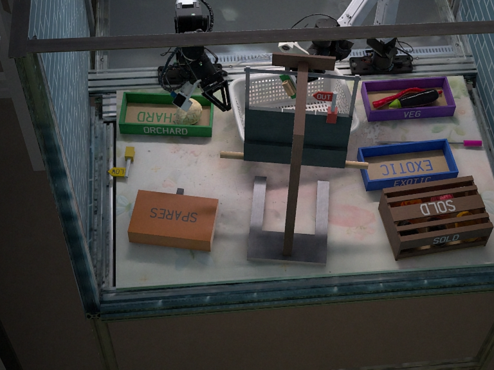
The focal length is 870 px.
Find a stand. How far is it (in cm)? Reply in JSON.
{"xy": [319, 146], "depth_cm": 229.1}
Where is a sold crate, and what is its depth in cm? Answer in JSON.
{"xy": [388, 210], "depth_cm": 237.1}
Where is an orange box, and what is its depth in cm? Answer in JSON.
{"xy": [145, 226], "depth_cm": 233.3}
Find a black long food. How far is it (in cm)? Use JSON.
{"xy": [420, 100], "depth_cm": 268.7}
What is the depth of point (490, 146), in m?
2.691
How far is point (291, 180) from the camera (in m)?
2.073
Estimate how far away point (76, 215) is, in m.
1.925
